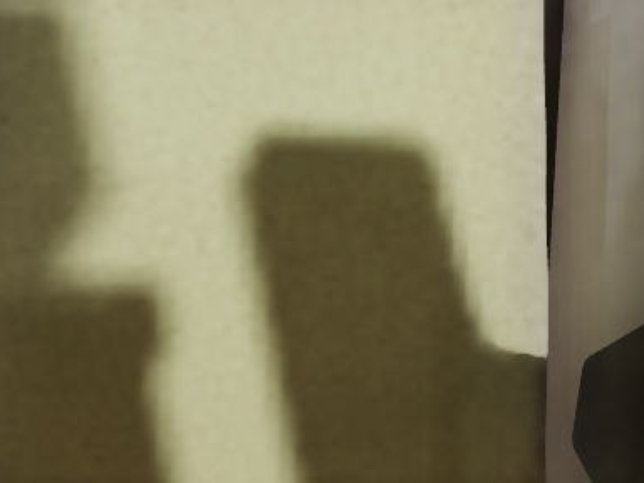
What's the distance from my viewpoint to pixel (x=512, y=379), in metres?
about 0.089 metres
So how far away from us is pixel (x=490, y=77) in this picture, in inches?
about 3.5 inches
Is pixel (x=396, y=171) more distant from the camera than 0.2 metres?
no
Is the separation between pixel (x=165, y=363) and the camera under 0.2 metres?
yes
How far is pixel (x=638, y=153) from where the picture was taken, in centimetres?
about 9.5 centimetres
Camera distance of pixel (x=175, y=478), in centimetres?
about 8.4 centimetres
